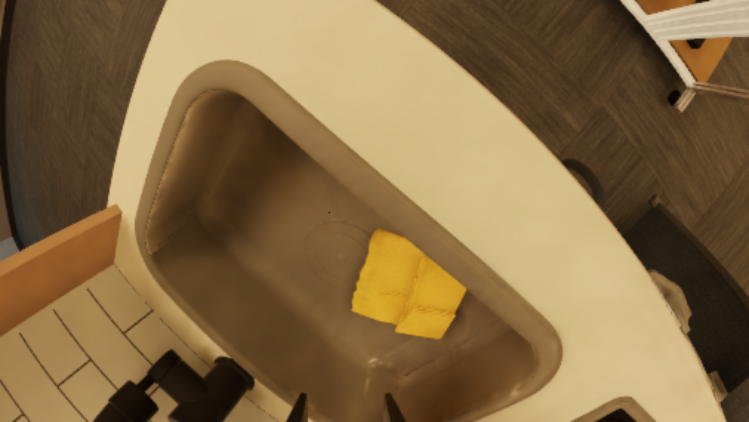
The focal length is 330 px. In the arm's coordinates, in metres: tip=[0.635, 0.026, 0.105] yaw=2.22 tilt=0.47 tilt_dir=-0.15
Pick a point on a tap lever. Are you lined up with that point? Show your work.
Tap lever: pixel (168, 363)
Spot straight below the gripper: (395, 286)
Gap right in the picture ≈ -0.127 m
Gap up in the picture ≈ -0.039 m
Picture right, in the arm's axes = (cos(yaw), sin(yaw)) = (cos(2.22), sin(2.22)) = (-0.605, 0.797)
Picture up, in the arm's axes = (-sin(yaw), cos(yaw)) = (-0.797, -0.605)
Move = gap right × picture right + gap up × picture up = -0.127 × (-0.605, 0.797) + (-0.039) × (-0.797, -0.605) = (0.108, -0.078) m
New position = tip + move = (0.635, 0.026) + (0.108, -0.078) = (0.743, -0.052) m
Length of the move = √(0.108² + (-0.078)²) = 0.133 m
Lined up (within 0.02 m)? 0.133 ≥ 0.02, so no
